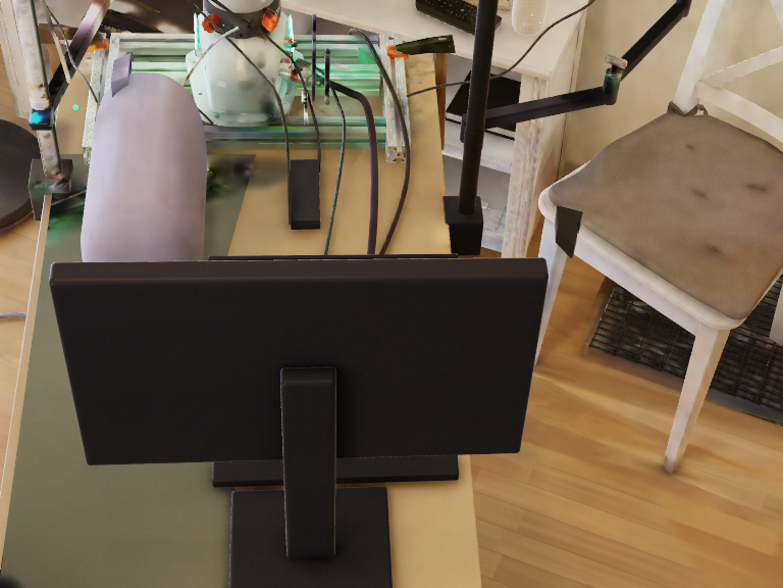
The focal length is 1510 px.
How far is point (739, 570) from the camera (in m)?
2.829
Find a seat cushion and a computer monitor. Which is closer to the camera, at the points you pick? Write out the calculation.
Seat cushion: at (744, 225), depth ≈ 273.1 cm
Computer monitor: at (430, 374), depth ≈ 166.8 cm
Depths: 166.8 < 273.1
Closer: computer monitor
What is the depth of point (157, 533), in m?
1.897
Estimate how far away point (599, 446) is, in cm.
298.6
